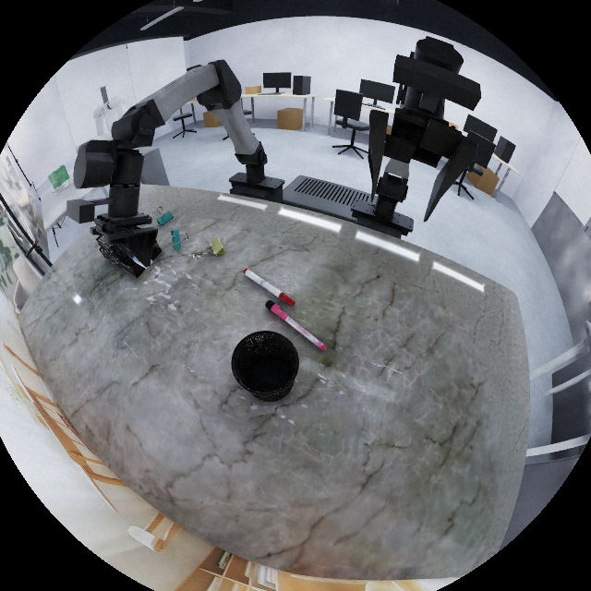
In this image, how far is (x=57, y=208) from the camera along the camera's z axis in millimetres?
788

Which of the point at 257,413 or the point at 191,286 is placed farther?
the point at 191,286

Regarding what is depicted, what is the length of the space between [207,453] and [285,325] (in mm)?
272

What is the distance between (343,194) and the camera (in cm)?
86.6

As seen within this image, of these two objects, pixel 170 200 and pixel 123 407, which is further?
pixel 170 200

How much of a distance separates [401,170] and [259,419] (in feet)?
2.058

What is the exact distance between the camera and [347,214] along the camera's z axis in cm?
78.0

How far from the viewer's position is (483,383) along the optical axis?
34.4 centimetres

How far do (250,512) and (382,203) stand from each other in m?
0.754

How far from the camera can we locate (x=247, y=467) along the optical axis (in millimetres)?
274

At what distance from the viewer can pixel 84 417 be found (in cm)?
27.0

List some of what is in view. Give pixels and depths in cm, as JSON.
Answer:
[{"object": "black mesh pen cup", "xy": [269, 373], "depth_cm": 36.5}]

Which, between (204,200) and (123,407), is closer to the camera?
(123,407)

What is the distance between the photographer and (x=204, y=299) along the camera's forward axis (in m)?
0.447

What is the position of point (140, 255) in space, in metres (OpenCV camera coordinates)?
(-0.280, -0.073, 0.338)

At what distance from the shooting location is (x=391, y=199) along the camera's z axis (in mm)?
551

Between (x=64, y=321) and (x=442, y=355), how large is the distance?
94.8cm

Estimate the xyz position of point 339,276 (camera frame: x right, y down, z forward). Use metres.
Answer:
(0.097, -0.042, 0.492)
